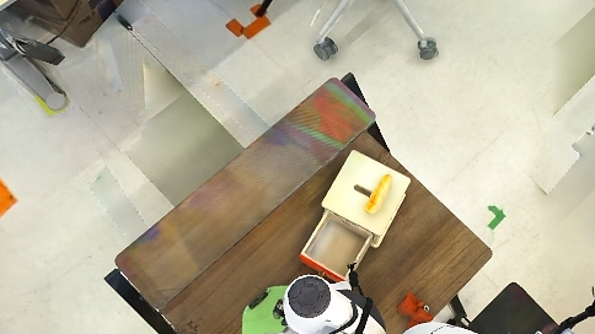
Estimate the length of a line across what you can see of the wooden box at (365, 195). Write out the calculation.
Real size ≈ 14.9 cm
Edge pixels: (351, 222), (382, 164)
Apparent size = √((382 − 351)² + (222 − 164)²) = 66 px
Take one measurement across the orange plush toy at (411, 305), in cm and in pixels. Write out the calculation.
Real size ≈ 6.4 cm
Edge pixels: (405, 295), (420, 321)
Apparent size = √((420 − 405)² + (321 − 295)²) = 30 px
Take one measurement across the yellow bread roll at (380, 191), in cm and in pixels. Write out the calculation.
Real size ≈ 10.0 cm
Edge pixels: (369, 214), (389, 174)
Apparent size = √((389 − 369)² + (214 − 174)²) = 45 px
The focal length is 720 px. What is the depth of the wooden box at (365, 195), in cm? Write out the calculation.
Depth = focal length × real size / apparent size = 720 × 14.9 / 66 = 162.5 cm
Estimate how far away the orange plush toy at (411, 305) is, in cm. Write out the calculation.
Depth = focal length × real size / apparent size = 720 × 6.4 / 30 = 153.6 cm
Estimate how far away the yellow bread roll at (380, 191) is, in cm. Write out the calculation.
Depth = focal length × real size / apparent size = 720 × 10.0 / 45 = 160.0 cm
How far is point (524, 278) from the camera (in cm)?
237.8
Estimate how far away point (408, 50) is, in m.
2.654
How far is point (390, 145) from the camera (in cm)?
251.1
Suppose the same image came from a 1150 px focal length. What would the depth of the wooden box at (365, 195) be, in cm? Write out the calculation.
Depth = focal length × real size / apparent size = 1150 × 14.9 / 66 = 259.6 cm
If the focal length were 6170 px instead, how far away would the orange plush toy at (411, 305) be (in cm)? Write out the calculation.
Depth = focal length × real size / apparent size = 6170 × 6.4 / 30 = 1316.3 cm
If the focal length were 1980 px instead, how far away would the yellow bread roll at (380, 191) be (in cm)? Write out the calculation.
Depth = focal length × real size / apparent size = 1980 × 10.0 / 45 = 440.0 cm
